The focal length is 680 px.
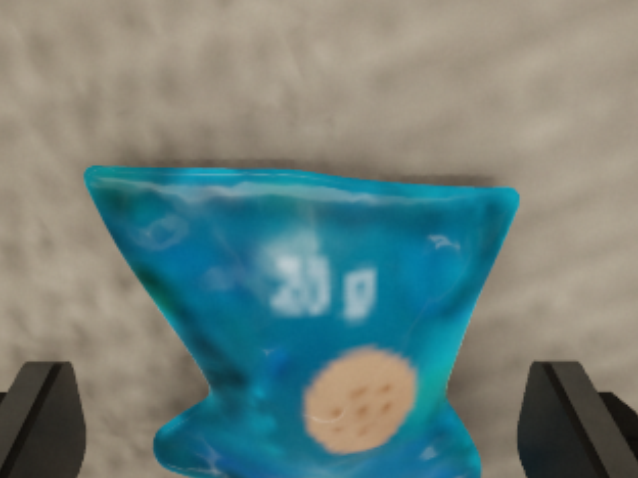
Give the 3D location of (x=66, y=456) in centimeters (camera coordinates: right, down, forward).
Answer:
(-4.3, 3.7, 11.2)

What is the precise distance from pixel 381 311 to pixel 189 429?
0.050 m

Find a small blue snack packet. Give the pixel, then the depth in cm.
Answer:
(295, 407), 12.0 cm

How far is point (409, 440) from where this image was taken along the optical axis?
0.134 metres

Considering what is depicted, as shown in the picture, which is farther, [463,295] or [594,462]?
[463,295]

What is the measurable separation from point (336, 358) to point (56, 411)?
4.7 centimetres

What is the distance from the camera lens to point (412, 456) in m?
0.138

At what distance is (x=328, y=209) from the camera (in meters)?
0.109

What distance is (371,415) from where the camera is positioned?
0.124 metres

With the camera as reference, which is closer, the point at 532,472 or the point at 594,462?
the point at 594,462

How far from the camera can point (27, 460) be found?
96mm

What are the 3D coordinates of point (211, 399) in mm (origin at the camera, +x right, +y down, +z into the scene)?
(-21, 31, 131)

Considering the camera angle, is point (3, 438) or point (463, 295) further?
point (463, 295)

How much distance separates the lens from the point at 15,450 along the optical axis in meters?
0.094

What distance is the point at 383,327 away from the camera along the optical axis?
0.117 metres

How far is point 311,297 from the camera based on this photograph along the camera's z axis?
0.112 m

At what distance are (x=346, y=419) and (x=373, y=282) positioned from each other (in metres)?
0.026
